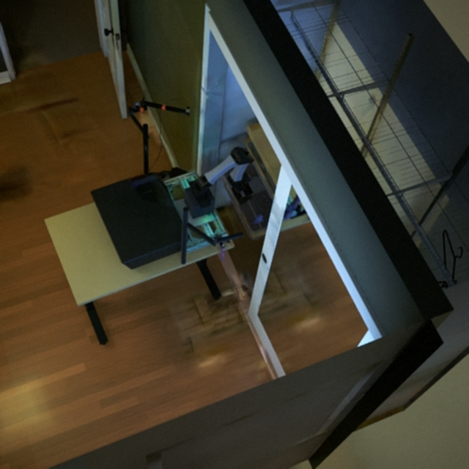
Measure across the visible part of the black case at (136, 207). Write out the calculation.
Real span ≈ 54.5 cm
Opposite edges: (124, 179), (159, 259)
Span in the image = √((159 - 124)² + (259 - 179)²) = 87 px
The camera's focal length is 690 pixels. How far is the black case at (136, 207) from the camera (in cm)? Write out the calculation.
Depth = focal length × real span / span in the image = 690 × 54.5 / 87 = 432.2 cm
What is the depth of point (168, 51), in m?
4.60
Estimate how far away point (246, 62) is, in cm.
320.1
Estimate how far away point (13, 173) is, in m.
5.35
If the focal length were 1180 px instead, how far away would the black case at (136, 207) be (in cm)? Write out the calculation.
Depth = focal length × real span / span in the image = 1180 × 54.5 / 87 = 739.2 cm
